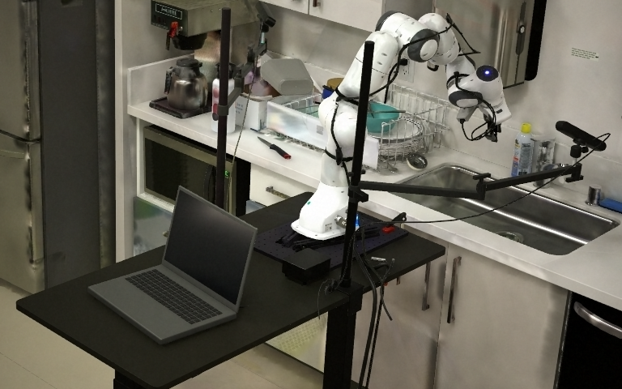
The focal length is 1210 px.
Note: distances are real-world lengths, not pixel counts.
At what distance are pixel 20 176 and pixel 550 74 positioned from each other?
7.002 ft

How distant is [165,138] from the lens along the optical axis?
4.852 metres

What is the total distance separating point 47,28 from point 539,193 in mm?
1975

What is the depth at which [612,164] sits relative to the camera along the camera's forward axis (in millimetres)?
4155

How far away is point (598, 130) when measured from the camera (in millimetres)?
4172

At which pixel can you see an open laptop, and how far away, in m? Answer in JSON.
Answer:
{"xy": [188, 285], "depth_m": 3.408}

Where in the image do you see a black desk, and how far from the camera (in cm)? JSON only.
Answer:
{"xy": [265, 310], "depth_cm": 334.1}

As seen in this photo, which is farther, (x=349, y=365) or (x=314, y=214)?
(x=349, y=365)

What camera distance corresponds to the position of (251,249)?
10.621 feet

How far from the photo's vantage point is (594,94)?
163.25 inches

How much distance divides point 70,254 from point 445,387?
5.956 feet

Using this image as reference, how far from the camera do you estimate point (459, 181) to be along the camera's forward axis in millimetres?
4483

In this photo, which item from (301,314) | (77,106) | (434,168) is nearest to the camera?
(301,314)

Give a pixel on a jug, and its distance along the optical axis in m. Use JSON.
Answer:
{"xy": [187, 91], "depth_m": 4.773}

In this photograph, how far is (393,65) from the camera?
4.715 meters

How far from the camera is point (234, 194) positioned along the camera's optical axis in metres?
4.689

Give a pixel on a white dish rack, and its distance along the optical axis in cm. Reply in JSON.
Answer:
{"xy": [304, 126], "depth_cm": 449.0}

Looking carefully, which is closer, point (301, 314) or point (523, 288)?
point (301, 314)

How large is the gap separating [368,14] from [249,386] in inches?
57.36

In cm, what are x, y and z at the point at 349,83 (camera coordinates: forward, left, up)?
(361.3, -11.5, 33.3)

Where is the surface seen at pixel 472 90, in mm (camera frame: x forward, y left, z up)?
(3916, -524, 338)
